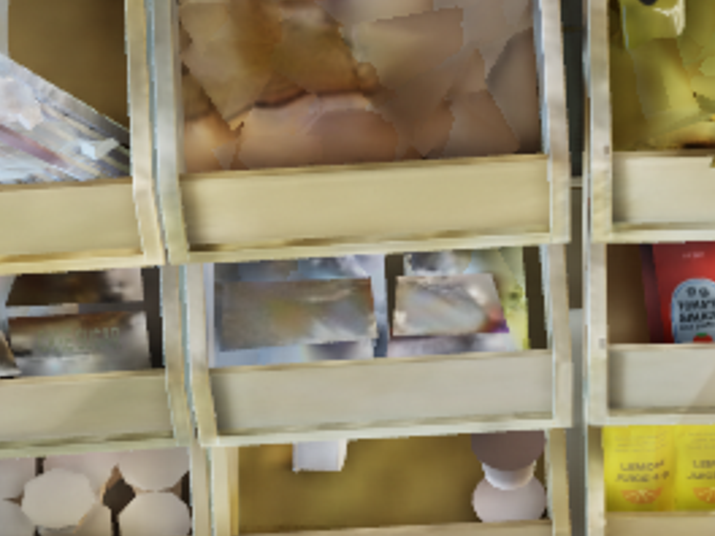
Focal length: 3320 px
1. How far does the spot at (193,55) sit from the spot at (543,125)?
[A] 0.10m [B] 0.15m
B
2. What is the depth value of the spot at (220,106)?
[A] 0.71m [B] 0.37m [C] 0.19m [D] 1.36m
D
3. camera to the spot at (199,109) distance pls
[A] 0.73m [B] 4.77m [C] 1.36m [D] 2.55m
C
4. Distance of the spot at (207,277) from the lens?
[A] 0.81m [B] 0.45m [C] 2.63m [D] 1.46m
D
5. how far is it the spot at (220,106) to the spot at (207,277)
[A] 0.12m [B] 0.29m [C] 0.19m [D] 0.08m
A
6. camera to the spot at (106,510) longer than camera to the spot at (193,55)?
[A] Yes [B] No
A
